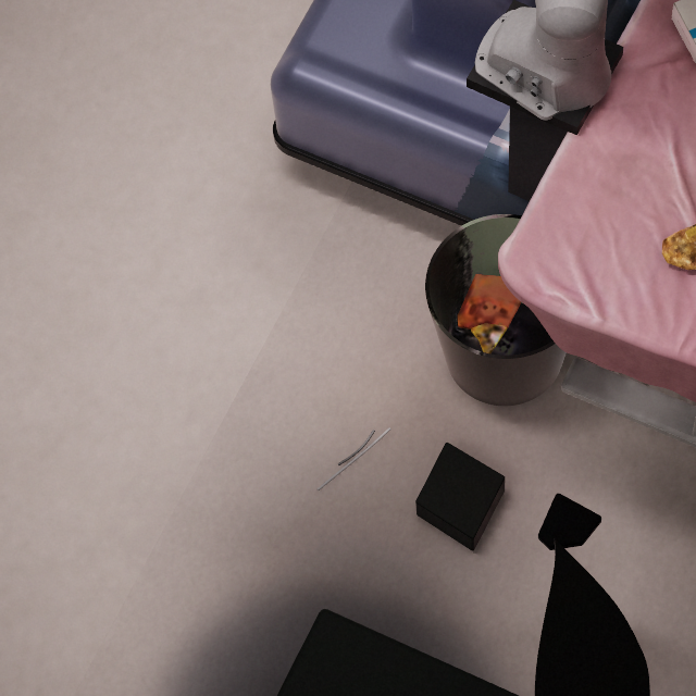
- Estimate depth: the spot at pixel (641, 253). Give it in feet.
- It's roughly 13 ft from the lens.
- Could you tell me how far apart the spot at pixel (649, 88) and the black block @ (467, 483) really are in feet?
- Roughly 3 ft in a straight line.
- Work out how far the black block @ (467, 483) is from the camera's viewpoint. Give it in feet.
- Maybe 15 ft.
- I need to know: is the spot at pixel (533, 378) nearer the camera than the spot at pixel (607, 321) is?
- no
- 6 ft: is the spot at pixel (559, 139) farther than that from the camera?
- yes
